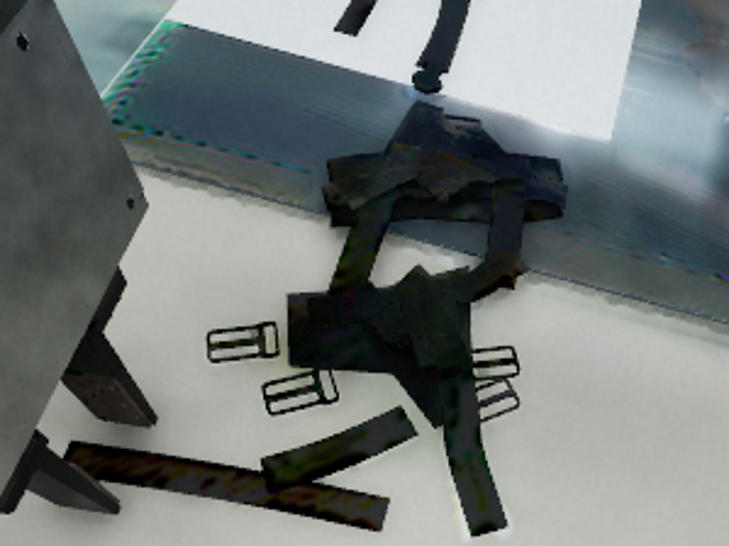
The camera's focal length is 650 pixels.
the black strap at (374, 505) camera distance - 295 mm
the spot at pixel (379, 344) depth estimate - 342 mm
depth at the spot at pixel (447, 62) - 473 mm
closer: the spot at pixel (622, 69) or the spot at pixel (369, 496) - the spot at pixel (369, 496)
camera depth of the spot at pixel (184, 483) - 308 mm
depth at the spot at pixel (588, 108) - 448 mm
